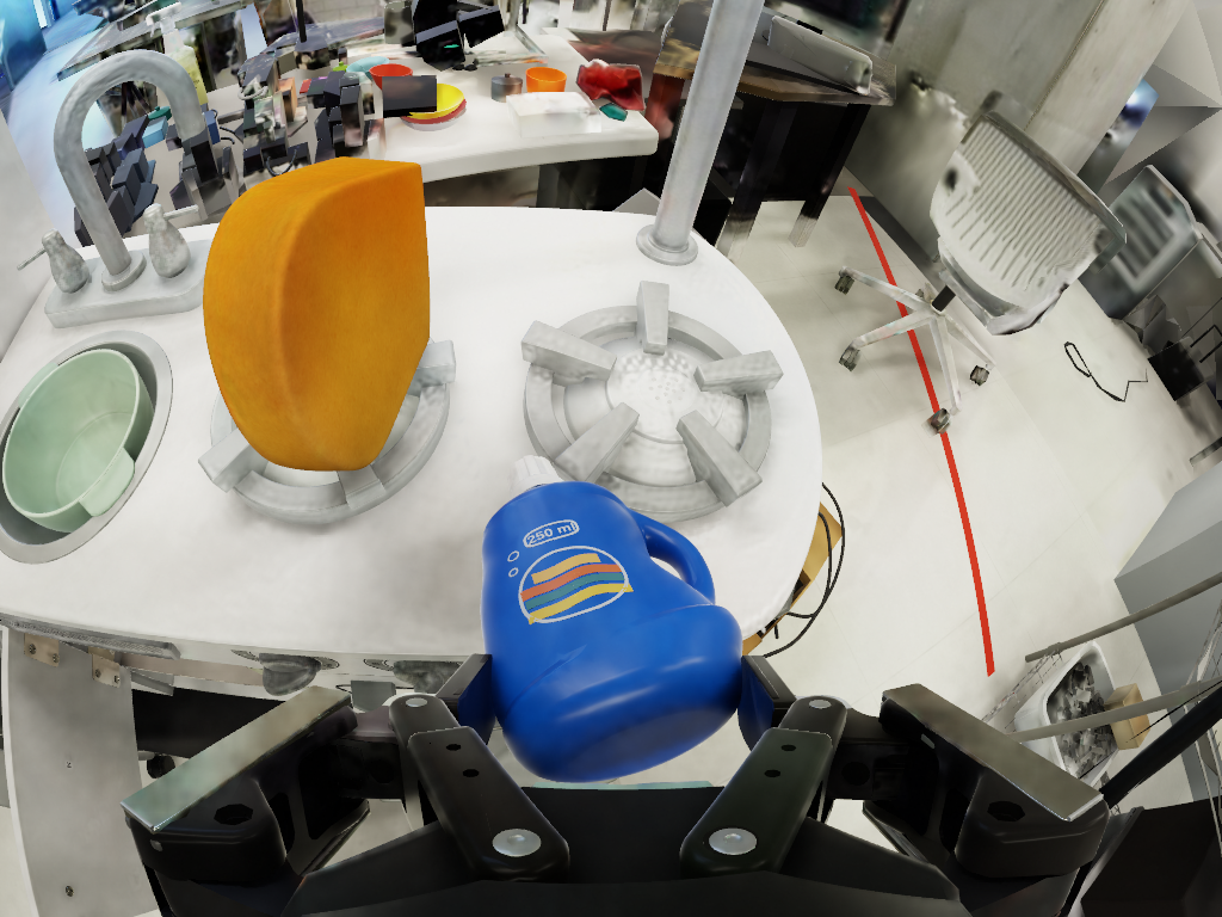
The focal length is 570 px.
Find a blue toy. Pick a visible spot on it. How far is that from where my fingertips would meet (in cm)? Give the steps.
Where the fingertips would meet: pixel (616, 685), depth: about 15.6 cm
Blue toy: pixel (576, 708), depth: about 12.3 cm
Forward = object depth - fingertip depth = 12.3 - 15.6 = -3.3 cm
Right of the fingertips: about -1.0 cm
Down from the fingertips: about -0.8 cm
Distance = sqrt(forward^2 + right^2 + down^2) = sqrt((-3.3)^2 + (-1.0)^2 + (-0.8)^2) = 3.5 cm
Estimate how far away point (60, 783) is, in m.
0.23
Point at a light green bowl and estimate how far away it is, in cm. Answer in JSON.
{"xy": [69, 474], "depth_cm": 25.2}
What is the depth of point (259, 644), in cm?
20.2
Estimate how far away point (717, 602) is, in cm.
24.8
